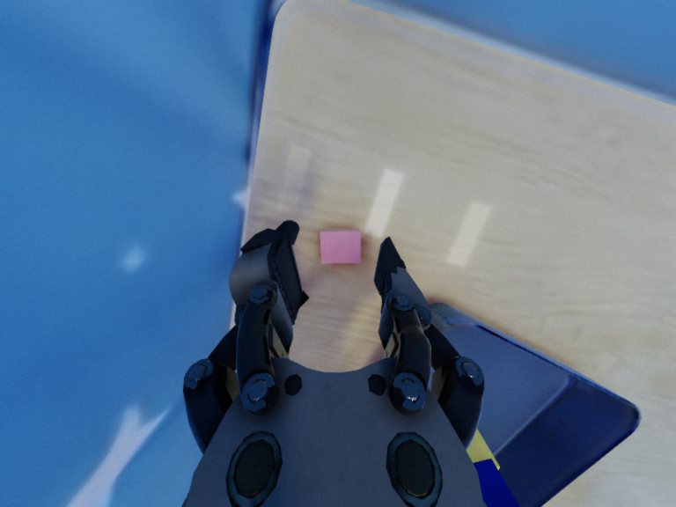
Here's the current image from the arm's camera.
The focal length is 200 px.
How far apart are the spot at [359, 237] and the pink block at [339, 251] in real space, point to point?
about 1.8 cm
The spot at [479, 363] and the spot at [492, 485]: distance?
about 8.7 cm
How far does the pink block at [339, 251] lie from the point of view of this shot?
about 14.5 cm
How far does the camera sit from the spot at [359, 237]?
about 14.2 cm
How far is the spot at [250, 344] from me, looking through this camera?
about 6.2 cm
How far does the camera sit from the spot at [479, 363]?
about 18.3 cm
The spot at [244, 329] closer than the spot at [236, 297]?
yes
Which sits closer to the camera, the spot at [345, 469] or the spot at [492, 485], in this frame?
the spot at [345, 469]
